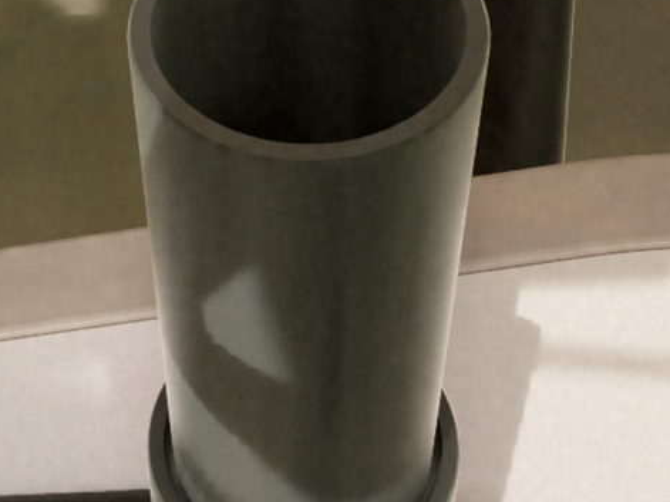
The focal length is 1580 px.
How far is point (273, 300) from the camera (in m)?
0.120
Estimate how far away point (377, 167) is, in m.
0.108
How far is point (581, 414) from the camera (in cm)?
19.4
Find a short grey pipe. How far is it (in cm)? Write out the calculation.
Location: (290, 403)
Opposite edges: (146, 213), (459, 257)
Apparent span = √((459 - 146)² + (257 - 213)²) = 316 px
Real span ≈ 2.5 cm
Distance from the camera = focal length × real span / apparent span = 1580 × 2.5 / 316 = 12.5 cm
